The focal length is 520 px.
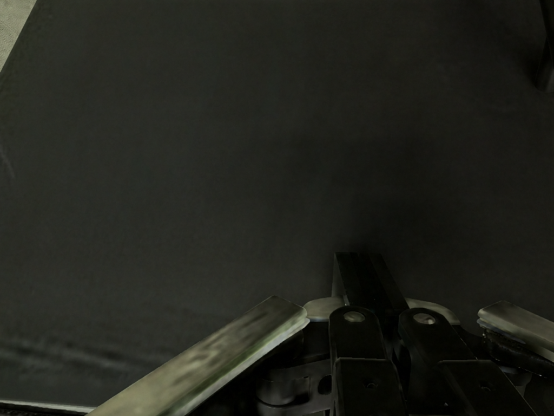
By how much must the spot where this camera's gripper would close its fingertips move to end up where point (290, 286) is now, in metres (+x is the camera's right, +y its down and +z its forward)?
(-0.021, 0.004, 0.014)

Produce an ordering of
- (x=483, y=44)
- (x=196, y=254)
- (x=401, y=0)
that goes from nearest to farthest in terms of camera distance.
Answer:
1. (x=196, y=254)
2. (x=483, y=44)
3. (x=401, y=0)

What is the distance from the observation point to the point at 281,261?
19.0cm

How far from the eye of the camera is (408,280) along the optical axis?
0.18 meters

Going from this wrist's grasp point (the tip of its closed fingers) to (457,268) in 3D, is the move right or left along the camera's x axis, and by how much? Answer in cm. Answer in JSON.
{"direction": "right", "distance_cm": 3.4}

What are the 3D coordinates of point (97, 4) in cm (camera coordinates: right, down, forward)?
(-10.3, -11.7, 30.1)

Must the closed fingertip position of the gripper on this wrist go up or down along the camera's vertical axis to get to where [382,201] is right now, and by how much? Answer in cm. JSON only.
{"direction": "up", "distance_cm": 2.6}

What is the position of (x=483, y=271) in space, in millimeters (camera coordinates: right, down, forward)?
(68, 21, 172)

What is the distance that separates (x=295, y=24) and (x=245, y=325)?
18.3 cm

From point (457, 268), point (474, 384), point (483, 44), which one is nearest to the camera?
point (474, 384)

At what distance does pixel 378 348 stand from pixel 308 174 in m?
0.10

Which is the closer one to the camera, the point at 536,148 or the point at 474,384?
the point at 474,384

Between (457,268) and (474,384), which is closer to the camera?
(474,384)

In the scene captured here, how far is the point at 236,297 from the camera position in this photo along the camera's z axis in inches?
7.36

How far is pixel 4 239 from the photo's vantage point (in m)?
0.23

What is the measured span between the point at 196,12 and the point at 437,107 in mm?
142

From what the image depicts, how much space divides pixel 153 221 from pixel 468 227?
12.1 cm

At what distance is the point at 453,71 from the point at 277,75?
3.01 inches

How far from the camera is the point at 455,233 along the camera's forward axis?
7.12 inches

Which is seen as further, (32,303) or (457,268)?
(32,303)

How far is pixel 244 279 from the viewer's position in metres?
0.19

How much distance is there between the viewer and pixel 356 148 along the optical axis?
8.22 inches

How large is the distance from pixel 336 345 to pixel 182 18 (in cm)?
21.9

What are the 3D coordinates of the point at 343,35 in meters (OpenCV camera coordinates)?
(0.031, -0.080, 0.243)

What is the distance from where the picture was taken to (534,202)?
0.18m

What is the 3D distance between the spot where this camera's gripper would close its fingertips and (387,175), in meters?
0.05

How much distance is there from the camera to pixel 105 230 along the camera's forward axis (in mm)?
216
